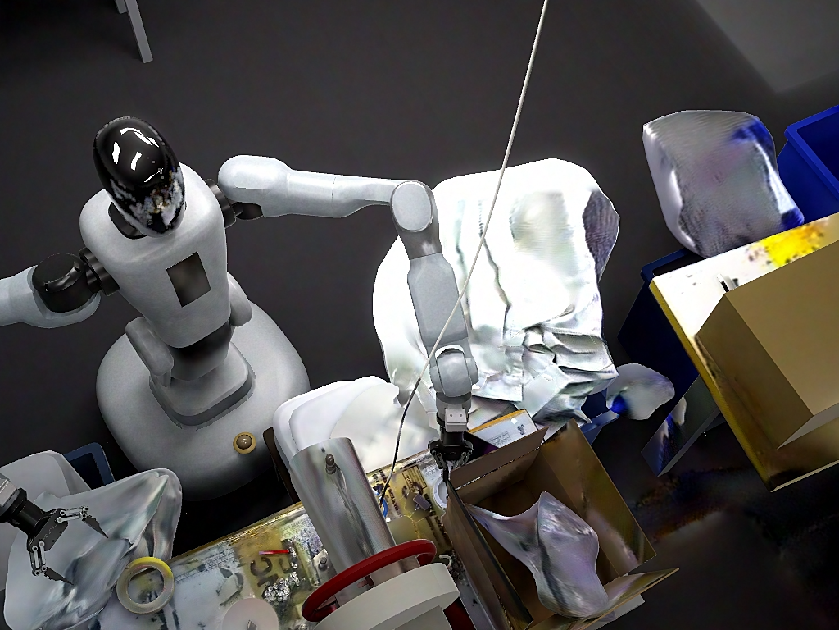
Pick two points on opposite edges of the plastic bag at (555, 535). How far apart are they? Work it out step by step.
True span ≈ 14.2 cm
Edges: (522, 562), (579, 517)
Span in pixels = √((579 − 522)² + (562 − 517)²) = 73 px
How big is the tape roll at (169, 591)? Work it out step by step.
True span ≈ 11.8 cm
Edges: (126, 566), (165, 605)
Span in pixels = √((165 − 126)² + (605 − 566)²) = 55 px
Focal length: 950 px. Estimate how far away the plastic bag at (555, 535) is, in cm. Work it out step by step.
Depth = focal length × true span ÷ span in pixels = 950 × 14.2 ÷ 73 = 184.8 cm
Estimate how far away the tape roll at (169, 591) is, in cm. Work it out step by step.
Depth = focal length × true span ÷ span in pixels = 950 × 11.8 ÷ 55 = 203.8 cm
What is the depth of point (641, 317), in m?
2.932
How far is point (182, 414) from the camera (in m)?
2.593
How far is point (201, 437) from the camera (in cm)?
263.9
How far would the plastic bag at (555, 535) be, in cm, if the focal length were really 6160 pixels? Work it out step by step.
Depth = focal length × true span ÷ span in pixels = 6160 × 14.2 ÷ 73 = 1198.2 cm
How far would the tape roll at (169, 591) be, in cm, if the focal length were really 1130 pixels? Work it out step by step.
Depth = focal length × true span ÷ span in pixels = 1130 × 11.8 ÷ 55 = 242.4 cm
